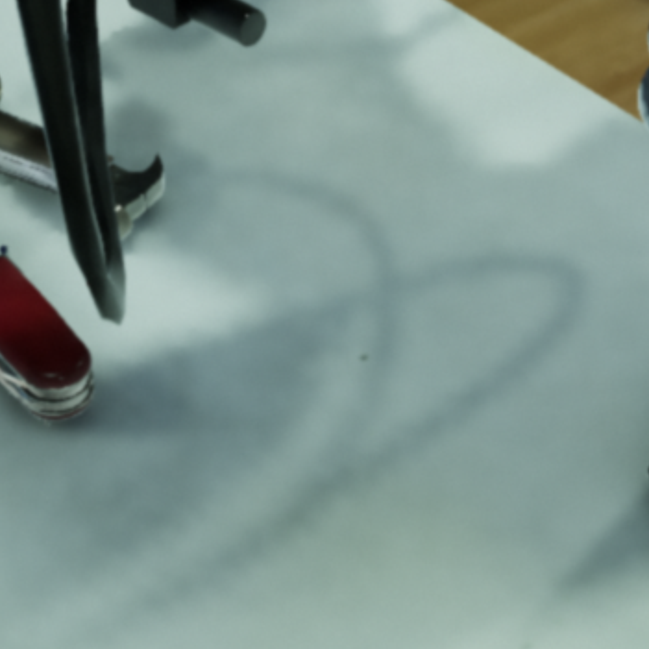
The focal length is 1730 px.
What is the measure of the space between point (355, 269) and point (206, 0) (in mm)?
90

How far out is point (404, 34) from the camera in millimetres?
544

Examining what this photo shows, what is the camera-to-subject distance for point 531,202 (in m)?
0.482

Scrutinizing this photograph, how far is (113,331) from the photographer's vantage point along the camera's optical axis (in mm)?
439

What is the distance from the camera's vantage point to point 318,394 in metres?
0.425

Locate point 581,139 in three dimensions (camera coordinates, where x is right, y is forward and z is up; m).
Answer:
(0.074, 0.504, 0.054)

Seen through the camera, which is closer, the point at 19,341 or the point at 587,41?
the point at 19,341

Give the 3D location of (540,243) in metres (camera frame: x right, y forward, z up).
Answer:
(0.058, 0.469, 0.022)

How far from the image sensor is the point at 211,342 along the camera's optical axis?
437mm

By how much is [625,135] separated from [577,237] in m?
0.050

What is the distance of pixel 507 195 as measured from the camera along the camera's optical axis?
1.589 feet

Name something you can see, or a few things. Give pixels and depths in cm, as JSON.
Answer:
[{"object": "hammer keychain", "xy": [24, 150], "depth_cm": 47.3}]

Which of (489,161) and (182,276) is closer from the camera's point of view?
(182,276)

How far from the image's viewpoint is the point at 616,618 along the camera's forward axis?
37.7 cm

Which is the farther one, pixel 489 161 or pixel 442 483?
pixel 489 161

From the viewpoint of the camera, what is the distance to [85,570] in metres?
0.382

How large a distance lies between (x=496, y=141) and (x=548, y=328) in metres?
0.080

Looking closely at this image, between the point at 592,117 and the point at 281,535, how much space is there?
0.606 feet
